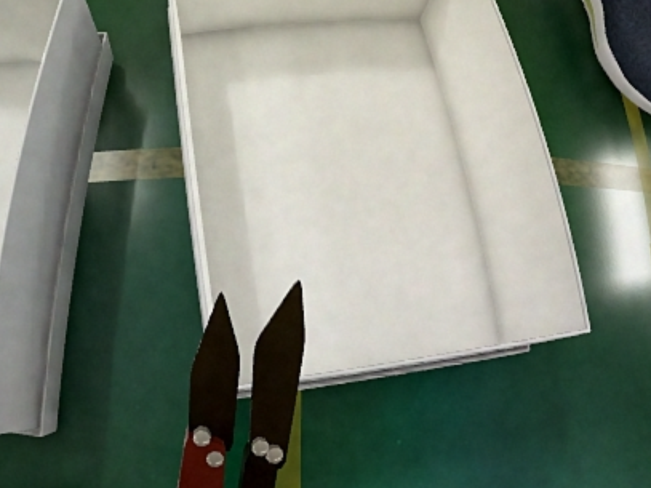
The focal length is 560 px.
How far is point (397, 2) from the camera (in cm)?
41.9
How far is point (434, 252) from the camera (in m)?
0.416
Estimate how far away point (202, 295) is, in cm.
28.5
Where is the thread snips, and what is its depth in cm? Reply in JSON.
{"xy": [202, 487], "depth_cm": 12.5}
